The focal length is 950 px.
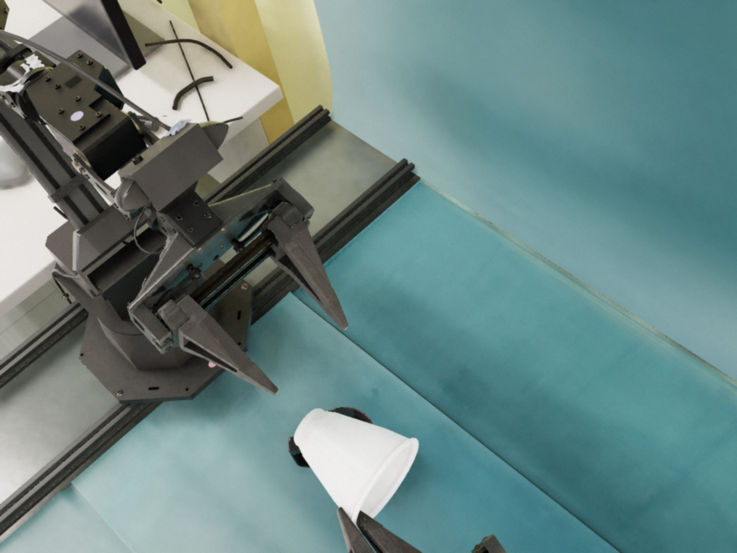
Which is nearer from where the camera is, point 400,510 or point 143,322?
point 143,322

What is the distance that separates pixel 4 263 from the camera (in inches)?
51.14

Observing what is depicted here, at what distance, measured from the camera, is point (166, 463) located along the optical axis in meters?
1.077

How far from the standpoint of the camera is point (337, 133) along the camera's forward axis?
4.396 feet

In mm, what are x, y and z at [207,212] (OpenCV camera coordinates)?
(-114, -45, 672)

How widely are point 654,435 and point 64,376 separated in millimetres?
705

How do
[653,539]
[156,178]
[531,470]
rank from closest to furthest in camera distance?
[156,178], [653,539], [531,470]

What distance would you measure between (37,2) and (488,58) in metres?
0.985

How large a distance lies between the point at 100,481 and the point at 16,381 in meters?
0.203

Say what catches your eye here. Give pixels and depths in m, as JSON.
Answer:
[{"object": "white cup", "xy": [331, 443], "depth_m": 0.704}]

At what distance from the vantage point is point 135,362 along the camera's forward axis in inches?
42.65

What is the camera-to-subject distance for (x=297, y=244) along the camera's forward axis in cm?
69.3

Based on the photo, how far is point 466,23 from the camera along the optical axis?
0.972 m

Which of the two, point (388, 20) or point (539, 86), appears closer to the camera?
point (539, 86)

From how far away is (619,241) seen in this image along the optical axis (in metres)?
1.028

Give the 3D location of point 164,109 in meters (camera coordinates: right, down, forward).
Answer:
(-0.306, -0.251, 1.424)

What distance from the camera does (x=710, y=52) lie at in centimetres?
74.9

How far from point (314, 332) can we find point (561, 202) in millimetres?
330
